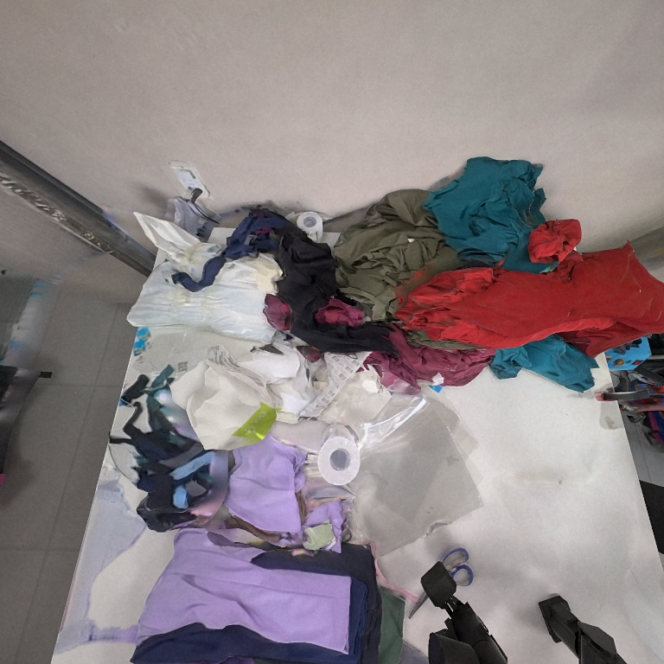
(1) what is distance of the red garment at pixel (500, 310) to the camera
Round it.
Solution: 0.52 m
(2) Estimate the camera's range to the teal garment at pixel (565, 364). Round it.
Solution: 0.64 m
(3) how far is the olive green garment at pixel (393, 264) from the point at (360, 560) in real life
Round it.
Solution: 0.75 m
